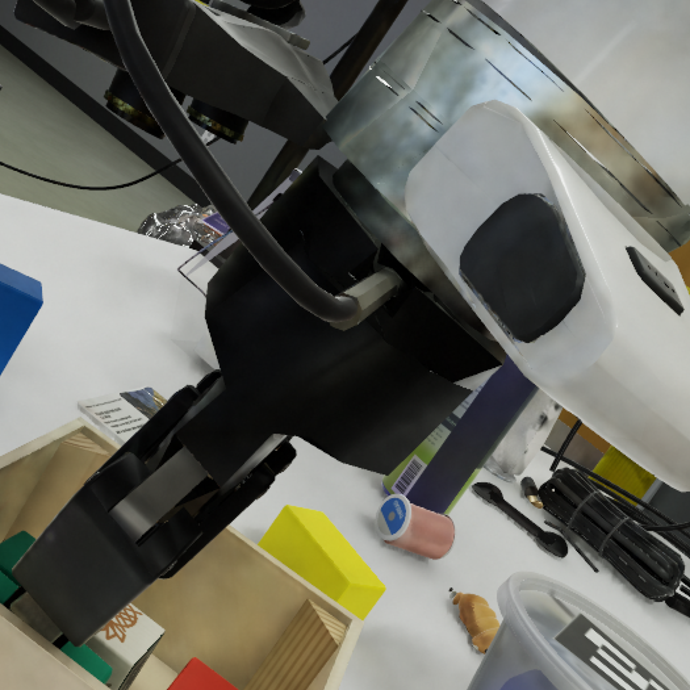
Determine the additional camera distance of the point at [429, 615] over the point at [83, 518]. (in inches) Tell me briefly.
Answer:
The point at [429, 615] is farther by 14.4in.
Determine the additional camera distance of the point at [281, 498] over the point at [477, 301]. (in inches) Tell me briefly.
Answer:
The point at [281, 498] is farther by 16.1in.
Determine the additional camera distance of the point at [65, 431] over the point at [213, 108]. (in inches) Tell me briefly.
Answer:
The point at [65, 431] is farther by 3.1in.
